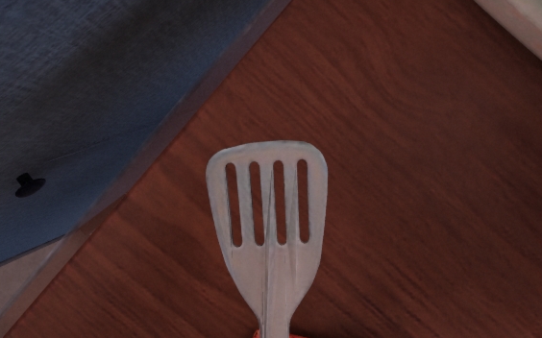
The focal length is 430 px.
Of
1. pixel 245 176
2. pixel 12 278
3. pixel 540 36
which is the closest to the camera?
pixel 245 176

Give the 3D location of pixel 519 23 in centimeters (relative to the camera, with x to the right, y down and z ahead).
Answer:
(11.4, -6.7, 20.1)

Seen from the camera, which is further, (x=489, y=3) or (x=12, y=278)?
(x=12, y=278)

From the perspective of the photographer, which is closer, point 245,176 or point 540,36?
point 245,176

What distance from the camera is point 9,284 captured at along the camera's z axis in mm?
949

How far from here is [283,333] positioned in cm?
13.6

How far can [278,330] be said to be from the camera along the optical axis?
0.446 ft

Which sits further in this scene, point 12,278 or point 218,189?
point 12,278

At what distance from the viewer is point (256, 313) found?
137mm

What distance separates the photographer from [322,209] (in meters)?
0.13

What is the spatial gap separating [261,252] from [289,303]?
1.9 cm

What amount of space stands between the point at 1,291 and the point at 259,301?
102.9 centimetres

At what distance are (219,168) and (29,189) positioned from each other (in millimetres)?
284

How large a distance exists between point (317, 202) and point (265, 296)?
0.110ft

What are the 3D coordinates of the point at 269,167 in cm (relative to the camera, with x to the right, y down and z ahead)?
(0.0, 0.0, 12.9)

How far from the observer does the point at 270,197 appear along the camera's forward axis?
5.11 inches

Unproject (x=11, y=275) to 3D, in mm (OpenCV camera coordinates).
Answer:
(-569, 233, 948)

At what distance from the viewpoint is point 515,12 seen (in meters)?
0.20

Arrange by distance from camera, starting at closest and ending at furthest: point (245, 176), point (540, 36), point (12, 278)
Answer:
point (245, 176) < point (540, 36) < point (12, 278)

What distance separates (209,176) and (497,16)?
0.17 metres

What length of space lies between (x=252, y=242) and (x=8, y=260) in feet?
2.24

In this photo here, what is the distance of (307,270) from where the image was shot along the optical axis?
0.14 m

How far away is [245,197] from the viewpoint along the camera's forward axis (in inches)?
5.16
